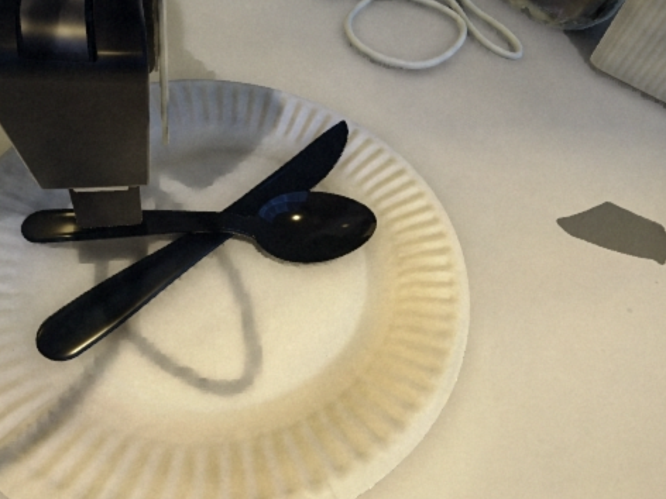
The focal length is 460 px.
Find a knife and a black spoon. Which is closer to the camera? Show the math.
Knife: at (74, 329), depth ~ 17.9 cm
Black spoon: at (299, 240), depth ~ 22.4 cm
Comparison: 17.9 < 22.4
Answer: knife
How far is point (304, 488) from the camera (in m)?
0.15
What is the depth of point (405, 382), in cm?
17.6
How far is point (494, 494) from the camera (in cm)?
17.4
